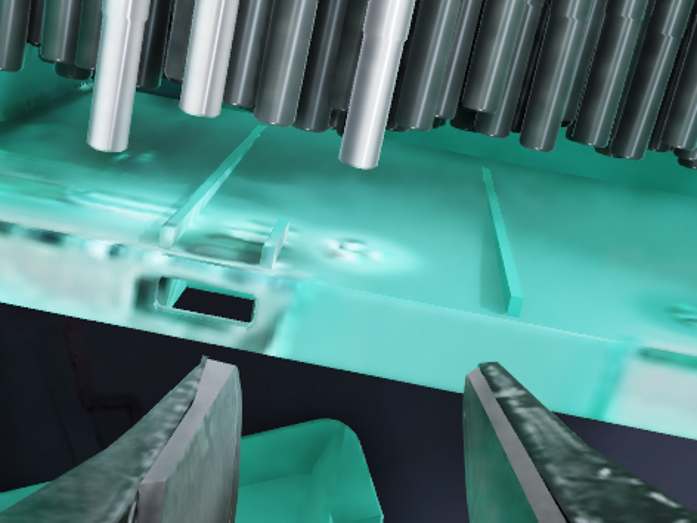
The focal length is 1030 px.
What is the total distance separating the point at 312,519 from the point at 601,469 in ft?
0.800

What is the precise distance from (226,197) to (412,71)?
0.055 metres

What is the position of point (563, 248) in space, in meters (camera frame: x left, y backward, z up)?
(-0.055, -0.265, 0.003)

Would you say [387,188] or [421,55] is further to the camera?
[387,188]

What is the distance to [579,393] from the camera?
0.213 m

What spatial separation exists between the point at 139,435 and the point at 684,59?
22.0 cm

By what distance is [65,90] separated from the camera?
0.321 m

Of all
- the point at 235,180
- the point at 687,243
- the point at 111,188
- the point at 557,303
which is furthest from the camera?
the point at 687,243

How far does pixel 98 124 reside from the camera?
0.766ft

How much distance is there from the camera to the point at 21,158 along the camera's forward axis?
0.839ft

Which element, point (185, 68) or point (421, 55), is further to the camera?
point (421, 55)

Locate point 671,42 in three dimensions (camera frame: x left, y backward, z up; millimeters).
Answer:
(-87, -279, 59)

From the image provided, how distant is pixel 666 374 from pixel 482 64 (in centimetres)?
9.2

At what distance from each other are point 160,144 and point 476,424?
180 mm

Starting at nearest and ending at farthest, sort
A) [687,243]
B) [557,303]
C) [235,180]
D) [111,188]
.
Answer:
[557,303] < [111,188] < [235,180] < [687,243]

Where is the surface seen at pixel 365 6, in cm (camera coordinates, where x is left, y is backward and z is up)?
(-0.4, -23.8, 5.9)

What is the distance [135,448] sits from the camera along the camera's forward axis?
109 millimetres

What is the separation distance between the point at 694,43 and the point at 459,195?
0.247 ft

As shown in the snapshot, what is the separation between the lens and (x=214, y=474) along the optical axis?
12.6cm

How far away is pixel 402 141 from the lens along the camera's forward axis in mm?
348

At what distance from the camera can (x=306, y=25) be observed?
23.3 centimetres

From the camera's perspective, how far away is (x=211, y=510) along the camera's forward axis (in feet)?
0.408

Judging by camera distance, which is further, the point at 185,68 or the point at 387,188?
the point at 387,188
